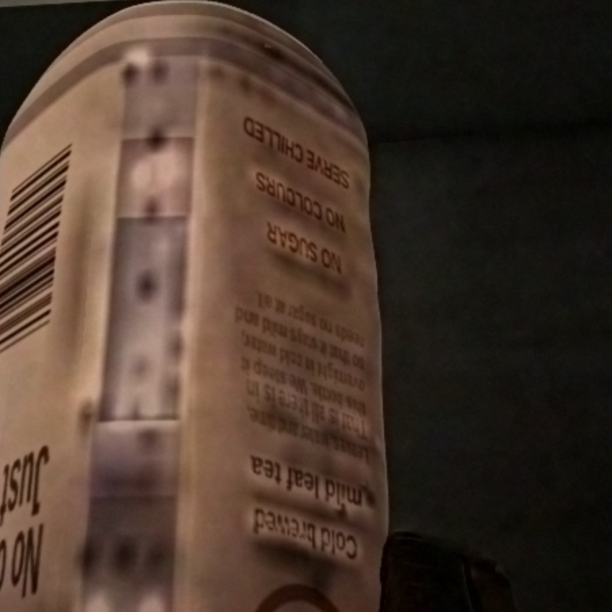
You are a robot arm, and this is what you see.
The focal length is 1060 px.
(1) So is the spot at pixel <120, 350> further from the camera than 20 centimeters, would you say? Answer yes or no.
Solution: no
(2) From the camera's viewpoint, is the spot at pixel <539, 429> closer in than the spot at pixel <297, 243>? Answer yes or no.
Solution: no
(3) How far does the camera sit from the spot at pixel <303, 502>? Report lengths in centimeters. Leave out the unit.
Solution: 15
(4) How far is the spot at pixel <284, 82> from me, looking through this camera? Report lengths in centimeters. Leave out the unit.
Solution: 18
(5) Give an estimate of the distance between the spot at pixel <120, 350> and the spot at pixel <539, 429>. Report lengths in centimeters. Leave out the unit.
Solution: 23
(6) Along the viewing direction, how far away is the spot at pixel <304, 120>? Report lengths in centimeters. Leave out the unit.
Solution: 18
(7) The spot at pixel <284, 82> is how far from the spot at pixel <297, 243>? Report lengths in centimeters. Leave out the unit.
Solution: 3
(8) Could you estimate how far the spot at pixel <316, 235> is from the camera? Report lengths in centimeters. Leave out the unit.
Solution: 17
